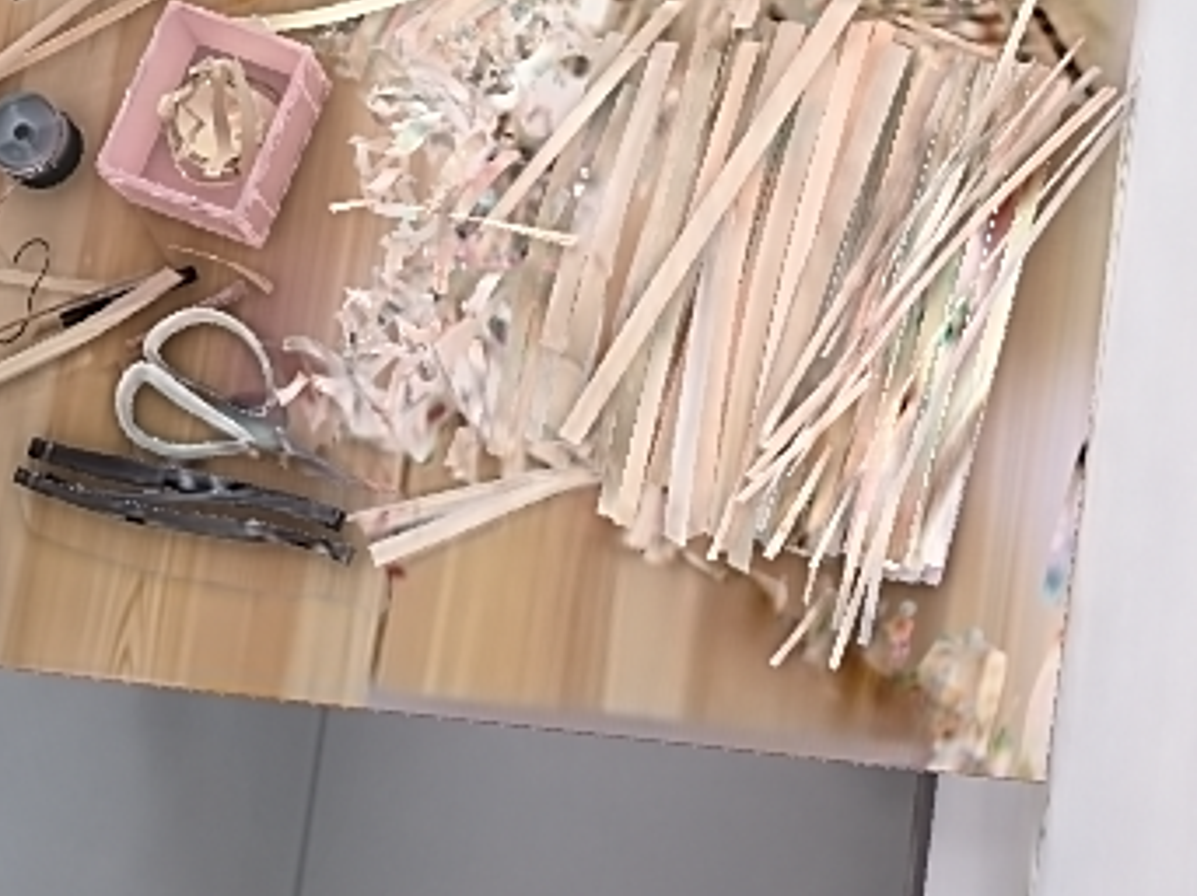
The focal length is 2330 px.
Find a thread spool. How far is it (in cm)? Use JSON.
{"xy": [36, 159], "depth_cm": 133.5}
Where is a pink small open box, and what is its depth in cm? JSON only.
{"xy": [145, 148], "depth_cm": 136.1}
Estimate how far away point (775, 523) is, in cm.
129.4
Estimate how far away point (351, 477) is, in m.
1.329
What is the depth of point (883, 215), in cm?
129.9
